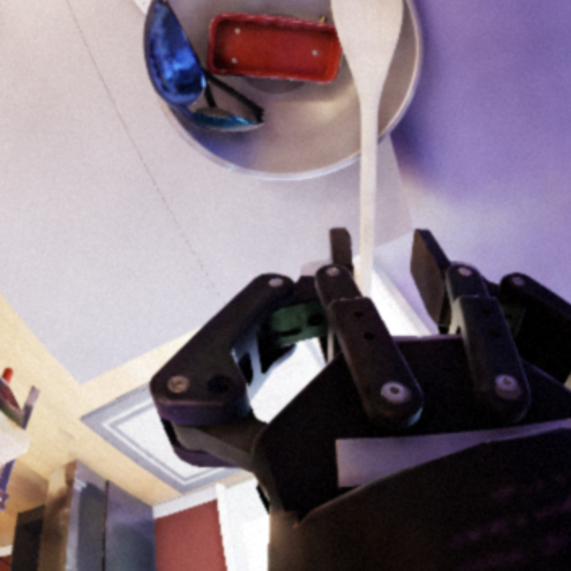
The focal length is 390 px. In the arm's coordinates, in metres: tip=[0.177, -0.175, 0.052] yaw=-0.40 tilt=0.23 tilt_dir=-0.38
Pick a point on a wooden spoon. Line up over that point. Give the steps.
Wooden spoon: pixel (369, 15)
Spot straight below the gripper: (310, 171)
Gap right in the image ≈ 0.041 m
Gap up in the image ≈ 0.118 m
Image right, in the arm's axes = (cos(yaw), sin(yaw)) = (cos(-0.40), sin(-0.40)) = (0.921, -0.389)
Image up, in the arm's axes = (-sin(yaw), cos(yaw)) = (0.389, 0.921)
Move = gap right × image right + gap up × image up = 0.041 × (0.921, -0.389) + 0.118 × (0.389, 0.921) = (0.084, 0.093) m
Target = tip + move = (0.177, -0.175) + (0.084, 0.093) = (0.261, -0.082) m
Length of the move = √(0.084² + 0.093²) = 0.125 m
Lined up already (within 0.02 m)? 0.125 ≥ 0.02, so no
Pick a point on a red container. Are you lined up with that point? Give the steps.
Red container: pixel (244, 46)
Spot straight below the gripper: (310, 171)
Gap right in the image ≈ -0.043 m
Gap up in the image ≈ 0.098 m
Image right, in the arm's axes = (cos(yaw), sin(yaw)) = (cos(-0.40), sin(-0.40)) = (0.921, -0.389)
Image up, in the arm's axes = (-sin(yaw), cos(yaw)) = (0.389, 0.921)
Move = gap right × image right + gap up × image up = -0.043 × (0.921, -0.389) + 0.098 × (0.389, 0.921) = (-0.001, 0.107) m
Target = tip + move = (0.177, -0.175) + (-0.001, 0.107) = (0.176, -0.068) m
Length of the move = √((-0.001)² + 0.107²) = 0.107 m
Lined up (within 0.02 m)? 0.107 ≥ 0.02, so no
